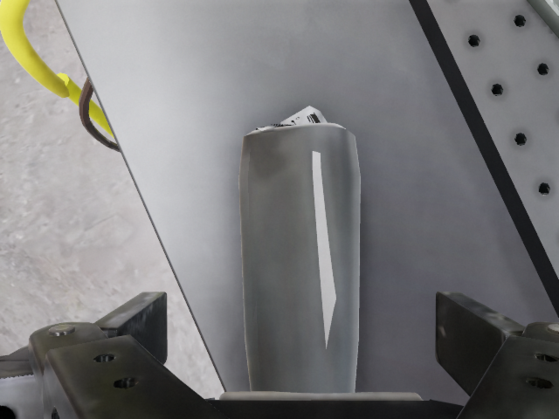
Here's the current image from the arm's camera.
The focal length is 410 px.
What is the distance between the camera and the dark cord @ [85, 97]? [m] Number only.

0.25

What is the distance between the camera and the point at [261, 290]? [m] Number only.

0.15

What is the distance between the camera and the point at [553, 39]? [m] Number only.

0.19

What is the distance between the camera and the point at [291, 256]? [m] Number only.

0.15

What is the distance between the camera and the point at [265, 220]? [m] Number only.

0.15

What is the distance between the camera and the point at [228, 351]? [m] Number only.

0.18

